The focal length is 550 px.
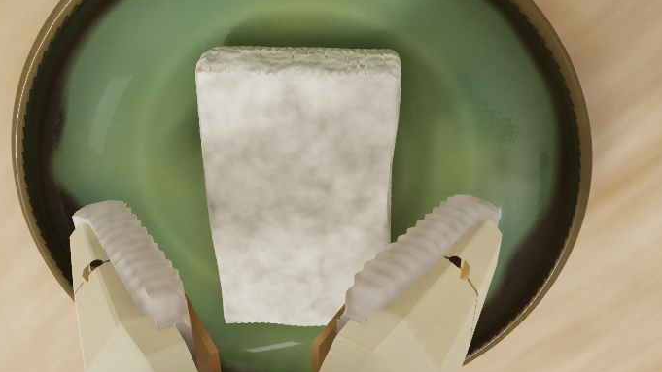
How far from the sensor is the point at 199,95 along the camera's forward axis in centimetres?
17.4

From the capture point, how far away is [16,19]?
21.1 cm

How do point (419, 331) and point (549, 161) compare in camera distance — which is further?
point (549, 161)

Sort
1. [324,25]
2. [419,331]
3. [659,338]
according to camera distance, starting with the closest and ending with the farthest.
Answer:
[419,331] < [324,25] < [659,338]

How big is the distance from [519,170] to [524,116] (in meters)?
0.023

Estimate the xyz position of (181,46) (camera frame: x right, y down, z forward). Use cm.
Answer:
(-5.3, -5.0, 19.6)

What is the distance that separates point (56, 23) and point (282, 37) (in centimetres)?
7.2

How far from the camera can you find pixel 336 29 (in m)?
0.195

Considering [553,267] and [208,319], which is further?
[208,319]

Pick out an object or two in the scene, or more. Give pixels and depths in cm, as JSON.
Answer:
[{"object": "mottled rectangular block", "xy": [273, 106], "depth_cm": 17.6}]

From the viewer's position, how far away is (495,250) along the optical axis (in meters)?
0.163

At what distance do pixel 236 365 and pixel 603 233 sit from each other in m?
0.180

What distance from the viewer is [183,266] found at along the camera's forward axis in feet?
0.793

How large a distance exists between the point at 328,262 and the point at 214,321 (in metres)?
0.075

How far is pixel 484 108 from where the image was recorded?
20.4cm

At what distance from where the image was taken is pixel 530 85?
0.189m

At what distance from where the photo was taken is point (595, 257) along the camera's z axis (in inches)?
10.33

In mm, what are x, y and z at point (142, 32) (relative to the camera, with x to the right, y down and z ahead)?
(-64, -52, 188)
